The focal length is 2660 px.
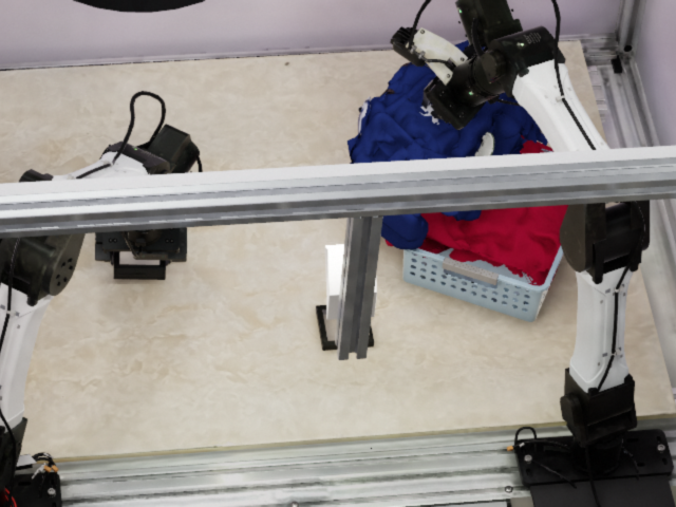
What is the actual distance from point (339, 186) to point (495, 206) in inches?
6.14

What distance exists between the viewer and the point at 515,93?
128.51 inches

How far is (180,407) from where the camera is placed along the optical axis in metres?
3.489

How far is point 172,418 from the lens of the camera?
11.405ft

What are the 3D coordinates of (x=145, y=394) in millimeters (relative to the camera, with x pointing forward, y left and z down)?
(3499, 254, 186)

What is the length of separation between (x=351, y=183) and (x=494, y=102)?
96.4cm

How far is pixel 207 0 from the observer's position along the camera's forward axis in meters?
3.869

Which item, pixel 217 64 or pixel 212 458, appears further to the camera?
pixel 217 64

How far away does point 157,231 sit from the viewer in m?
3.482

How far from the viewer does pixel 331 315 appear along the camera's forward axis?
275.0 centimetres

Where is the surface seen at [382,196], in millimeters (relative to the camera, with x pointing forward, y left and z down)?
(2571, -43, -55)

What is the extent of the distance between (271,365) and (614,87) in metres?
0.791

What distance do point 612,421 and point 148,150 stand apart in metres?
0.691

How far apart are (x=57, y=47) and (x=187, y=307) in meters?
0.527

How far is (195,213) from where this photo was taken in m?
2.553

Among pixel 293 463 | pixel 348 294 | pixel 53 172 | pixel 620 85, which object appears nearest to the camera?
pixel 348 294

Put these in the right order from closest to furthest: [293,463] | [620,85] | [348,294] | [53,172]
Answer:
1. [348,294]
2. [293,463]
3. [53,172]
4. [620,85]

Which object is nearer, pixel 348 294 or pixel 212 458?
pixel 348 294

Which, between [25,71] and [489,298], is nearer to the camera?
[489,298]

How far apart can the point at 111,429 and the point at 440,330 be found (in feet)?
1.553

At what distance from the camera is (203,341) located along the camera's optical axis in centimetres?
356.1

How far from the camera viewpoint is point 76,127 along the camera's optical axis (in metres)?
3.798

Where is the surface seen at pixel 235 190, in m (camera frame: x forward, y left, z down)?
(2.564, 0.099, -0.061)
